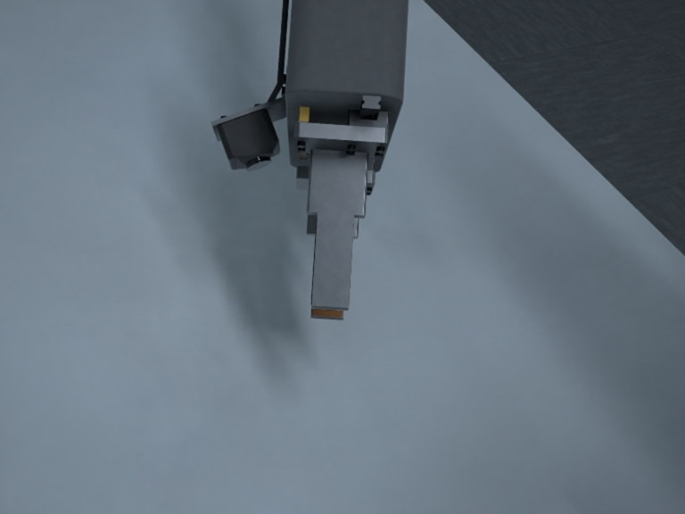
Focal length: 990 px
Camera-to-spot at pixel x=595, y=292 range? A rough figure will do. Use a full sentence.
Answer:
The spot at pixel x=595, y=292 has a depth from the camera of 58 cm.
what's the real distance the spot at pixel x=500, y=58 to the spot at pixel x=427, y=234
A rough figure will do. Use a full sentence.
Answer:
Measured in 3D, the distance from the spot at pixel x=500, y=58 to the spot at pixel x=427, y=234 is 179 cm.
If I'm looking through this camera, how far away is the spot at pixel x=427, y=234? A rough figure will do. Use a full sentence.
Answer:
Measured from the camera, the spot at pixel x=427, y=234 is 60 cm away.
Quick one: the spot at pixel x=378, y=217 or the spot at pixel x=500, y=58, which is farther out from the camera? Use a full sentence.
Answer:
When the spot at pixel x=500, y=58 and the spot at pixel x=378, y=217 are compared by camera distance, the farther is the spot at pixel x=500, y=58.
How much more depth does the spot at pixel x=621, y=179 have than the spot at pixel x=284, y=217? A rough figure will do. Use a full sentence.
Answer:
From the viewpoint, the spot at pixel x=621, y=179 is farther than the spot at pixel x=284, y=217 by approximately 144 cm.
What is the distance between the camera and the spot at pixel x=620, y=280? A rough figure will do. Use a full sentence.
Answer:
In this image, the depth of the spot at pixel x=620, y=280 is roughly 59 cm.
